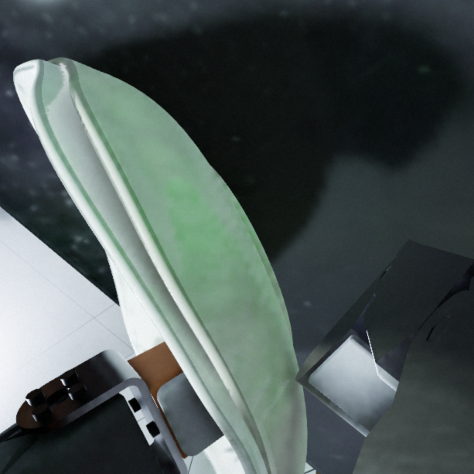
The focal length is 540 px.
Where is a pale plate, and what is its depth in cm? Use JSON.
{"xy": [226, 295], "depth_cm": 12.8}
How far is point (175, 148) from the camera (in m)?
0.142
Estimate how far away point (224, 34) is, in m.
0.229
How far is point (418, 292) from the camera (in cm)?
10.0
